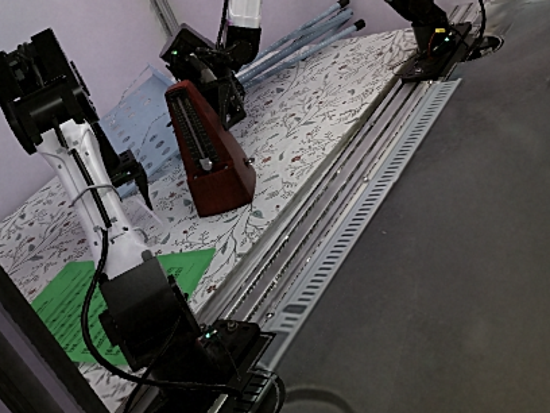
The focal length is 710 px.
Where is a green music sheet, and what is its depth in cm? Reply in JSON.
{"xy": [193, 284], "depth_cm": 97.1}
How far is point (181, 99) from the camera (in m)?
1.055
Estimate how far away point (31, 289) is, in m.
1.155
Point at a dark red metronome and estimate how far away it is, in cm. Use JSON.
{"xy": [204, 151], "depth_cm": 108.6}
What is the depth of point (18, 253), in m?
1.298
